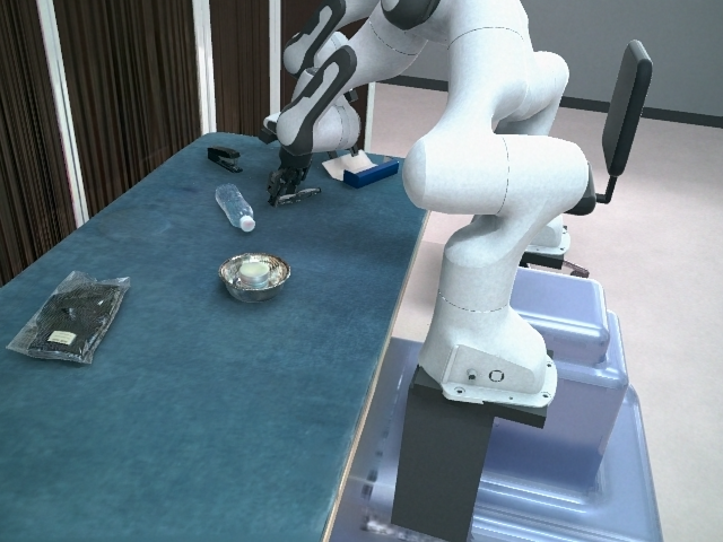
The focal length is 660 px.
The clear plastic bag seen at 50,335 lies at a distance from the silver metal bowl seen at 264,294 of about 0.36 metres.
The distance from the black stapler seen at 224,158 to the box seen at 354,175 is 0.35 metres.
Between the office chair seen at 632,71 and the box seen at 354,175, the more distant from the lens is the office chair.
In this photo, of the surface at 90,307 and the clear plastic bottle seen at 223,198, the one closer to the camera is the surface at 90,307.
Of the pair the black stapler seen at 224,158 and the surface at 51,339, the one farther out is the black stapler seen at 224,158.
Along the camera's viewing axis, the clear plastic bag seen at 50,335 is 1.05 metres out.
